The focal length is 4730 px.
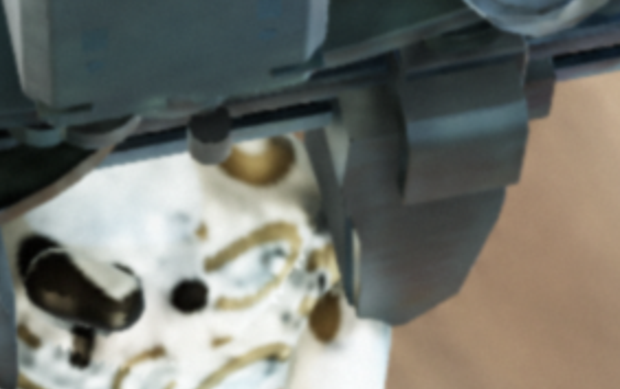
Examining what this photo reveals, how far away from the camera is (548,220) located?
1.840 feet

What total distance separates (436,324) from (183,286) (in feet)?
0.239

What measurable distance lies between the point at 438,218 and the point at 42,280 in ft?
0.135

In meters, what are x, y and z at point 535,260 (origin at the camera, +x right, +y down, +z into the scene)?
(0.027, 0.008, 0.559)

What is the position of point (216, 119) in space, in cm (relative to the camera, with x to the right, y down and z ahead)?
(-0.9, -0.7, 45.0)

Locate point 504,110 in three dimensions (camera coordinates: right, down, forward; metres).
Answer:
(0.019, -0.008, 0.457)

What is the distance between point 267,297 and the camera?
0.491 metres

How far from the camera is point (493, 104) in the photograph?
1.498ft

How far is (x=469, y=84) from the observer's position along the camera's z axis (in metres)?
0.457

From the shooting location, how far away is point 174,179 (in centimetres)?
49.1

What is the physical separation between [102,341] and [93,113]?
51 millimetres

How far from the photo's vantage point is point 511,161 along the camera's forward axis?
46.4 cm

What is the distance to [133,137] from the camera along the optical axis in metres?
0.466

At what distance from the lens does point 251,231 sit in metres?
0.490

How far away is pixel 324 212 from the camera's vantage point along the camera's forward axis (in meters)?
0.497
